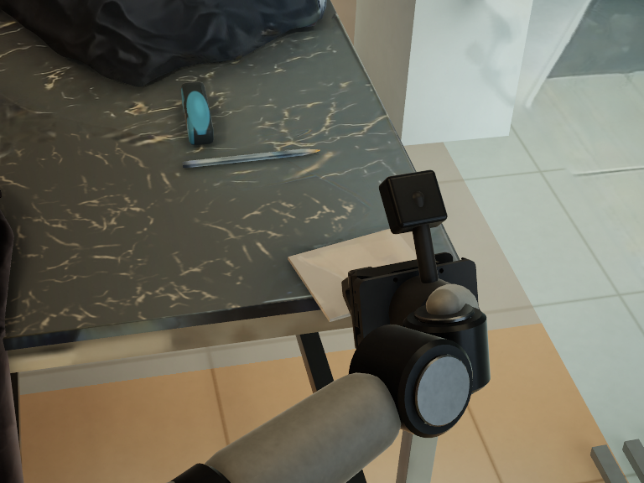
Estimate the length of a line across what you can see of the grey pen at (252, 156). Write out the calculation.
Physical span ≈ 14.5 cm
Opposite edges: (181, 164), (320, 150)
Span in pixels = √((320 - 181)² + (164 - 150)²) = 140 px
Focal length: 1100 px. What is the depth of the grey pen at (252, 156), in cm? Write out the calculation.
Distance from the camera = focal length × physical span / span in pixels = 1100 × 14.5 / 140 = 113.9 cm
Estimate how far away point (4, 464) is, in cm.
100.1
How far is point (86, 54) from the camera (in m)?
1.250
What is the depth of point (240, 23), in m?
1.294
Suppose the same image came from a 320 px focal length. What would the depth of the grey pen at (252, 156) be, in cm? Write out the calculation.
Distance from the camera = focal length × physical span / span in pixels = 320 × 14.5 / 140 = 33.1 cm
